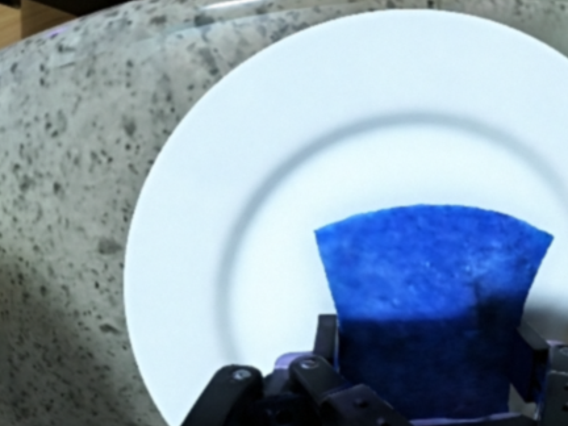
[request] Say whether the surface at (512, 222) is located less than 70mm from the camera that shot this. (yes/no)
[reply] No
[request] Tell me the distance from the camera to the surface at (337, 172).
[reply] ~151mm
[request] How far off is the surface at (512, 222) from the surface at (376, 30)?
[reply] ~77mm
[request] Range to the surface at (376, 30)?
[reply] ~127mm
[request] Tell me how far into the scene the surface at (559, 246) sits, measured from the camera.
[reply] ~144mm
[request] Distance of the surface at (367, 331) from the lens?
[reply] ~139mm
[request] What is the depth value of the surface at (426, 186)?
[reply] ~148mm
